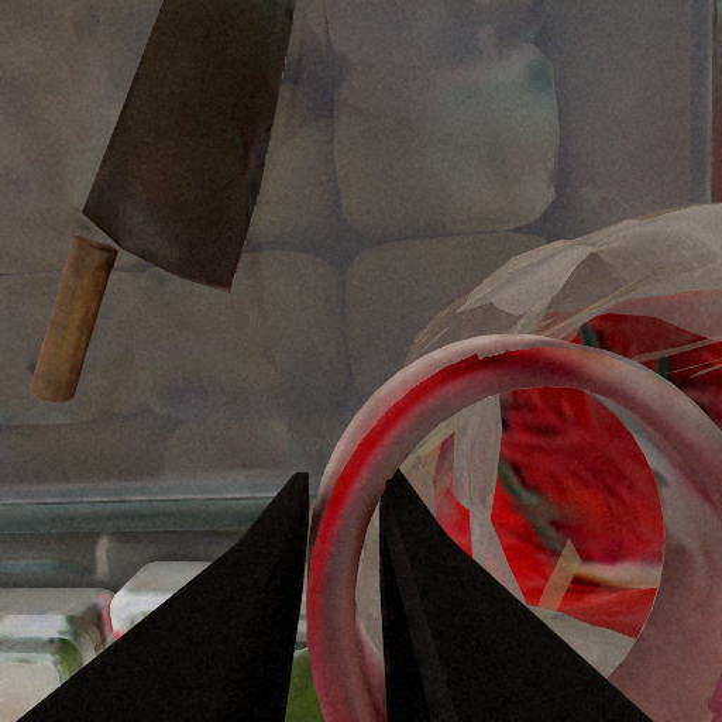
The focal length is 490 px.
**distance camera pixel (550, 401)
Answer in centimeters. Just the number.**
20.3

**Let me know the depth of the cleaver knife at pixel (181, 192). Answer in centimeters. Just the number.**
33.2

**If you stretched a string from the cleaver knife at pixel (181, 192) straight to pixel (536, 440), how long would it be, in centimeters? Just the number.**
27.5

